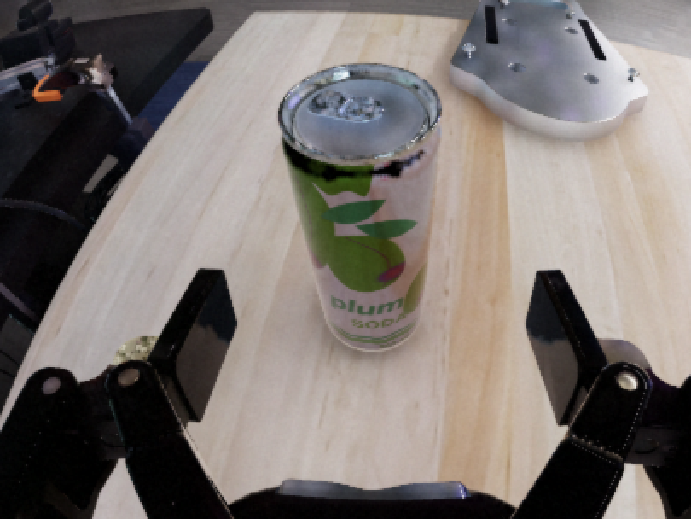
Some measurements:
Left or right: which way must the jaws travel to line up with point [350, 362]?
Left!
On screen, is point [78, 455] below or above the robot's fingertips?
Point [78, 455] appears below the robot's fingertips in the 2D image.
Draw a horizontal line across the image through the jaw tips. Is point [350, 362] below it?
Yes.
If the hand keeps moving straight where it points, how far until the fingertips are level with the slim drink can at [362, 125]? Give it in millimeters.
Approx. 22 mm.
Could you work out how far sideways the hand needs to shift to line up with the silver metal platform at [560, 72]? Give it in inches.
6.0 in right.
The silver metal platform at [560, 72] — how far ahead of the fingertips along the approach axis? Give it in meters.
The silver metal platform at [560, 72]: 0.271 m.
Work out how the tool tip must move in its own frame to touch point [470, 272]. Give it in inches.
Shift 1.9 in right, 2.9 in down and 3.9 in forward.
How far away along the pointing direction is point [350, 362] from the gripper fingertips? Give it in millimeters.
About 48 mm, forward only.
